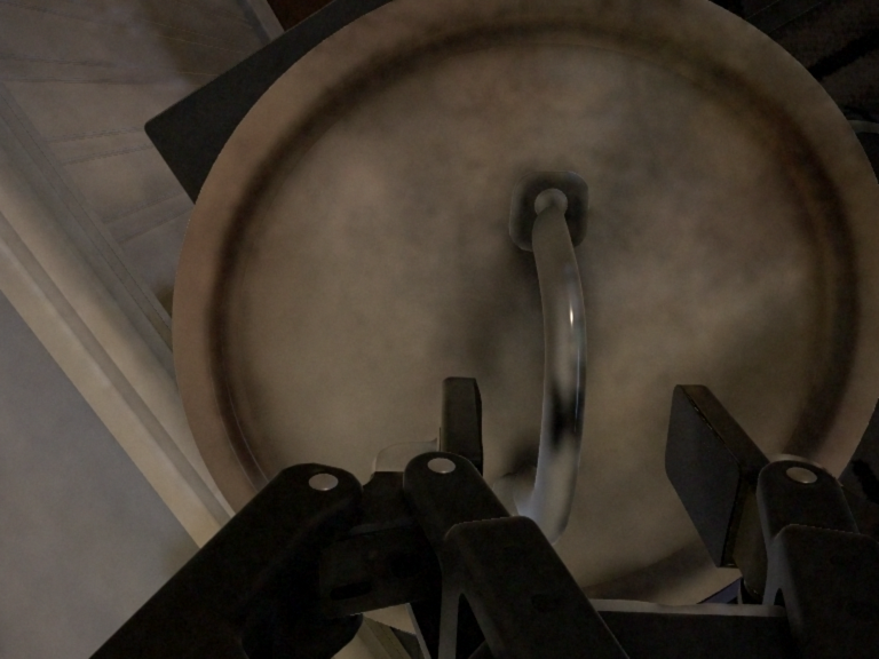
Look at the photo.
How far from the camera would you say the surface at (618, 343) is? 0.198 meters
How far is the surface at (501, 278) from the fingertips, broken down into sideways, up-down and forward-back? 0.013 meters left / 0.025 meters up / 0.031 meters forward
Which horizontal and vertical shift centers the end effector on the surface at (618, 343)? 0.018 meters right / 0.007 meters up
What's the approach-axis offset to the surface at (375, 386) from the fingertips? 0.032 meters
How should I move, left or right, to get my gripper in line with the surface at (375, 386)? Left
